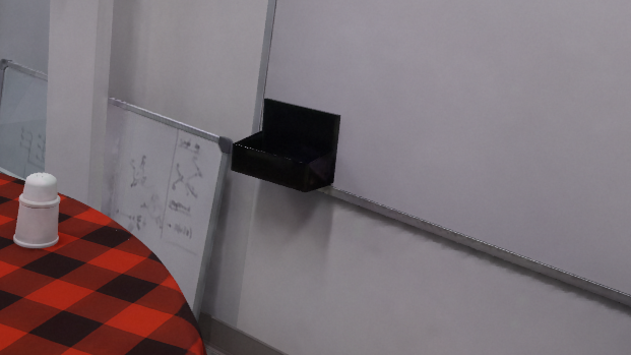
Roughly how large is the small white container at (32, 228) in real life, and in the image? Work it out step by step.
Real span ≈ 7.7 cm
Edge pixels: (35, 248), (37, 172)
Span in pixels = √((37 − 35)² + (248 − 172)²) = 76 px
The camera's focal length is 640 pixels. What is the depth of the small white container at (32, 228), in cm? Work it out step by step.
Depth = focal length × real span ÷ span in pixels = 640 × 7.7 ÷ 76 = 64.8 cm
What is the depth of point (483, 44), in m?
1.249
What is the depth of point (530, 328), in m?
1.320
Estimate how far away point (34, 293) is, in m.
0.578
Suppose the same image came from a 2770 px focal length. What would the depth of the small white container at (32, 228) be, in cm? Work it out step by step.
Depth = focal length × real span ÷ span in pixels = 2770 × 7.7 ÷ 76 = 280.6 cm
